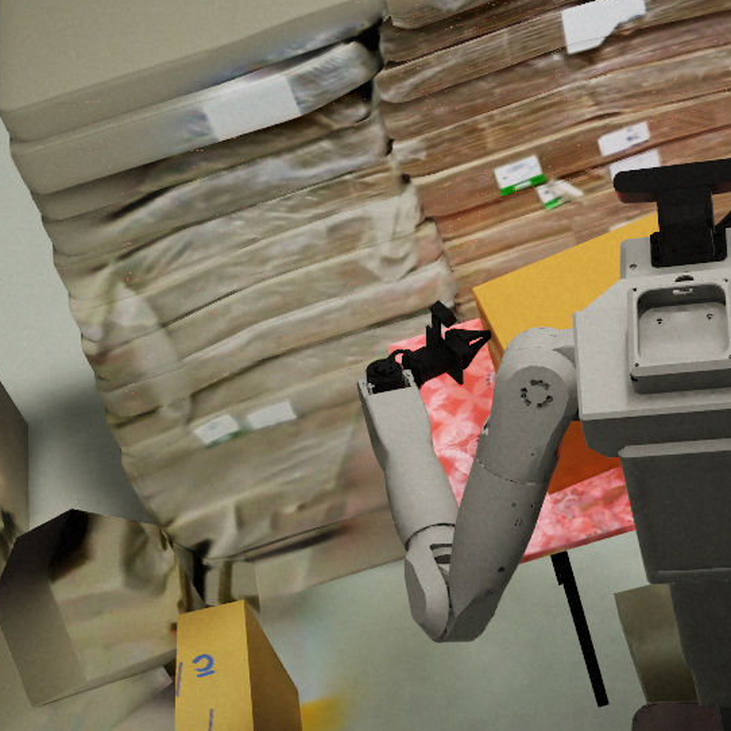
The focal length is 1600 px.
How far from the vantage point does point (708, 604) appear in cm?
244.7

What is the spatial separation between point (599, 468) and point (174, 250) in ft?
3.084

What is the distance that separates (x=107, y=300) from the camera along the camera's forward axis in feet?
10.561

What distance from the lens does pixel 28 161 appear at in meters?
2.929

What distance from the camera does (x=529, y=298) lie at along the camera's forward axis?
275.0 cm

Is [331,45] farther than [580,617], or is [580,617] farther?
[580,617]

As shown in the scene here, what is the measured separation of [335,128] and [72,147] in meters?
0.489

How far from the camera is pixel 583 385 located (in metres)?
1.940

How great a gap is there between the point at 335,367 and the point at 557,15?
0.910 metres

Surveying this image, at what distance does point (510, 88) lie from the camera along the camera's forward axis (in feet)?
9.955

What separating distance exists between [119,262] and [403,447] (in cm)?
88.1

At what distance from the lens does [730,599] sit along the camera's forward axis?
7.974ft

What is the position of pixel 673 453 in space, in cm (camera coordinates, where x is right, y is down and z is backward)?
(37.1, 10.6, -193.2)

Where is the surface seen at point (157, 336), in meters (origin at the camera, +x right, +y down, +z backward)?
(-0.427, -0.059, -3.280)

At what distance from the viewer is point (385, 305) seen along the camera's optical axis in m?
3.315

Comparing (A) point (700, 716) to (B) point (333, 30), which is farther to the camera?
(A) point (700, 716)

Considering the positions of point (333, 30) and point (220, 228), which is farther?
point (220, 228)
